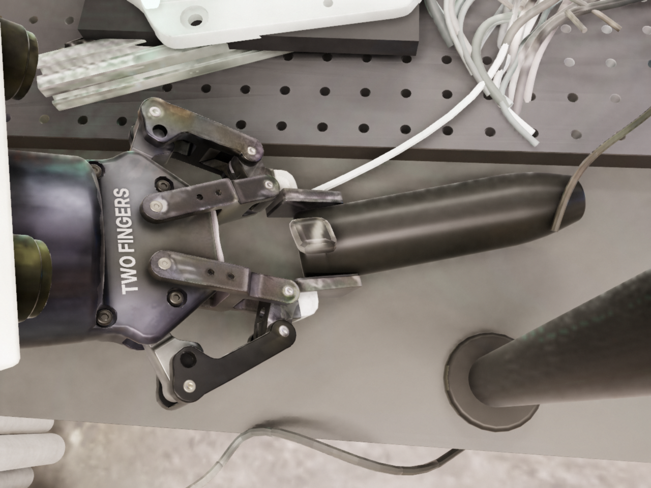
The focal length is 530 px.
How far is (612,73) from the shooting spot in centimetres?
32.6

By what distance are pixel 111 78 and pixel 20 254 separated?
22.8 centimetres

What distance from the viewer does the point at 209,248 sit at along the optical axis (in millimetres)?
231

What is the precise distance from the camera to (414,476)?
1.10 m

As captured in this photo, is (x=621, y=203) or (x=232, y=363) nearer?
(x=232, y=363)

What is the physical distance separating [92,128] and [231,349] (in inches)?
6.49

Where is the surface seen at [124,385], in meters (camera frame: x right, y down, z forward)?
(-0.113, 0.080, 0.297)

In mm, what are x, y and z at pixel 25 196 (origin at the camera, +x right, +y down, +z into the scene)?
(-99, -16, 174)

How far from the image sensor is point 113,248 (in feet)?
0.69

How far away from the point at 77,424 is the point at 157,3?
109.6 centimetres

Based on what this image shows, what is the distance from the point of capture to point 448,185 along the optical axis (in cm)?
27.5

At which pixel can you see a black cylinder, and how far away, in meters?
[483,209], 0.262 meters

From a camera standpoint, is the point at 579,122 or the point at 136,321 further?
the point at 579,122

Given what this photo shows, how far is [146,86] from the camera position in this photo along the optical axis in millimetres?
334

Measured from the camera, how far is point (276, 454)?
1.12 m

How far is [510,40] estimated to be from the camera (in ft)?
1.07

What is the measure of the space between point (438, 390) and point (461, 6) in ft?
0.78
